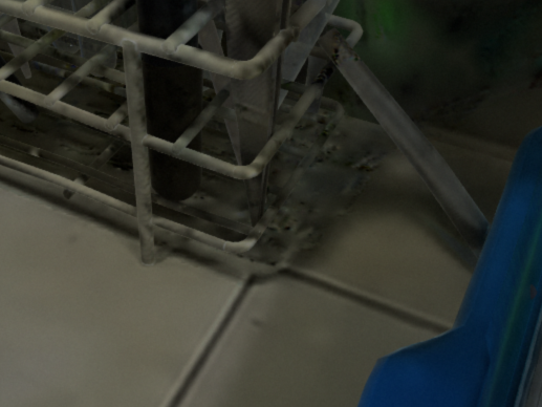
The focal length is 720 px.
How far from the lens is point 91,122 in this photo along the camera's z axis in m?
0.190

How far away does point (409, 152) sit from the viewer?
0.210 meters

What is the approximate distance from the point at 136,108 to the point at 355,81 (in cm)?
6.5

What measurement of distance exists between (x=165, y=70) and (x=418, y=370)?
0.306 ft

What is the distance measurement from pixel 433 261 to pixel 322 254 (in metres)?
0.034

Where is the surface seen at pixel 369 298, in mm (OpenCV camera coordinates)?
(29, 28, 215)

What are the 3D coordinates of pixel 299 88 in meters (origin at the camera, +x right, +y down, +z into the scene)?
(0.008, -0.032, 0.206)

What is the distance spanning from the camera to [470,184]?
25.7 centimetres

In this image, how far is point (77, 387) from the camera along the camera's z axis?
0.604 feet

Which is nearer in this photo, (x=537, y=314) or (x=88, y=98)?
(x=537, y=314)

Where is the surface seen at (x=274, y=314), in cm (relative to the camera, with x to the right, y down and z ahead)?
(0.1, 3.2, 20.8)

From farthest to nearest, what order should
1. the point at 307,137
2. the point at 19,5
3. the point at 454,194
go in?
the point at 307,137 → the point at 454,194 → the point at 19,5

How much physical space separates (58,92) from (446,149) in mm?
144

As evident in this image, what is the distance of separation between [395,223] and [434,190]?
3.1cm

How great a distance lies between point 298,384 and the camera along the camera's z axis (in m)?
0.191

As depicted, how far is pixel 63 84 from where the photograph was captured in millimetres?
197

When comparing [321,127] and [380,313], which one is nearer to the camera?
[380,313]

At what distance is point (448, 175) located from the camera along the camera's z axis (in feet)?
0.687

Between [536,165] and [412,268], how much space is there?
0.151 feet

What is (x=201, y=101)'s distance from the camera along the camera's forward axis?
0.192 metres

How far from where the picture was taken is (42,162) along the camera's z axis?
9.86 inches

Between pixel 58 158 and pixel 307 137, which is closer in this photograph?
pixel 58 158

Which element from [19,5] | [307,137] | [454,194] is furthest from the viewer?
[307,137]
